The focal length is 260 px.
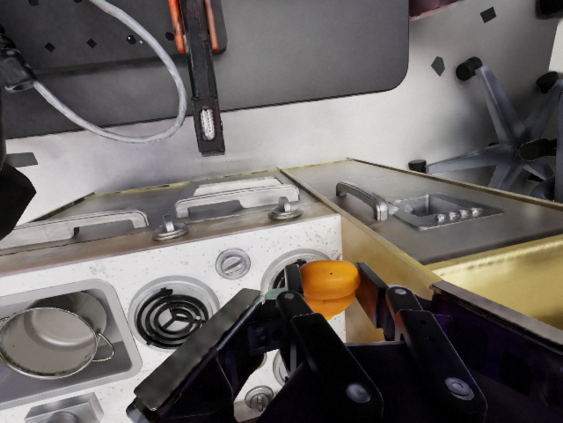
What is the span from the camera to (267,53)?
209 millimetres

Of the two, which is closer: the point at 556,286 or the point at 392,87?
the point at 392,87

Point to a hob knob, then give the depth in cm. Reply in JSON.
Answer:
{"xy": [230, 262], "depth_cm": 39.3}

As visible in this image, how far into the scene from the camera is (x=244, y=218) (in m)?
0.471

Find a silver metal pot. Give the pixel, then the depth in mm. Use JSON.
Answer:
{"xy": [44, 329], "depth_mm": 444}

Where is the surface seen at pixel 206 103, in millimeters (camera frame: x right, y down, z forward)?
(-48, -69, 169)

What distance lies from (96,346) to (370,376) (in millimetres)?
481

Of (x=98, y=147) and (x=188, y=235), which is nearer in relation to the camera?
(x=188, y=235)

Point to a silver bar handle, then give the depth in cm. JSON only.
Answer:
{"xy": [235, 202], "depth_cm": 60.7}

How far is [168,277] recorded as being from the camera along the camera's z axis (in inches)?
15.35

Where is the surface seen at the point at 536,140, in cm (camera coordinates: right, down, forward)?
(69.0, -19.2, 71.3)

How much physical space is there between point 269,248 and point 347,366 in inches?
13.50

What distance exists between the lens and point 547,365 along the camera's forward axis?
7.7 centimetres

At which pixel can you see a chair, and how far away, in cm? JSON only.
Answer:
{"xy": [530, 144], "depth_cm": 71.0}

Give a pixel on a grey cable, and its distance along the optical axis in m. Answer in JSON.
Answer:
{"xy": [114, 11], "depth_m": 0.141}

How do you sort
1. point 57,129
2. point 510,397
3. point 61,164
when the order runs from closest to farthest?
point 510,397 < point 57,129 < point 61,164

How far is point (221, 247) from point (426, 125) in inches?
38.65

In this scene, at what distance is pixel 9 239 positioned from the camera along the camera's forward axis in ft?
1.485

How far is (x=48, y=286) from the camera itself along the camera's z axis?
1.191 feet

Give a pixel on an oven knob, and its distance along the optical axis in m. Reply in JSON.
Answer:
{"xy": [177, 228], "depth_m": 0.416}

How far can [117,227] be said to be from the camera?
50.7cm

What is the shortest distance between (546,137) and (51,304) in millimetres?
1742

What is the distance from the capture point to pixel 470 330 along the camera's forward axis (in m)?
0.105
